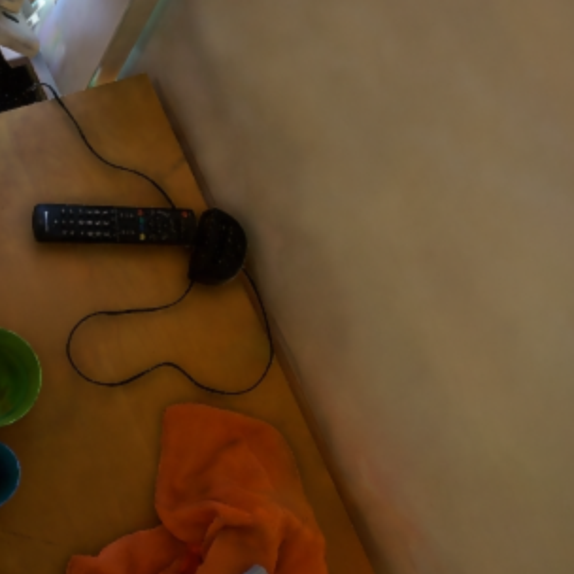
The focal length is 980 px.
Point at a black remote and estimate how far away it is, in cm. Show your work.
Pixel: (167, 219)
Edges: (32, 223), (196, 227)
Size in pixels = sqrt((196 - 32)^2 + (227 - 223)^2) = 164 px
Real size: about 21.3 cm
Distance = focal length * real size / size in pixels = 980 * 21.3 / 164 = 127.3 cm
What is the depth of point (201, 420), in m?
1.23
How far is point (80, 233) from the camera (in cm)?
123.3
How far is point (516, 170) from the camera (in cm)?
85.1
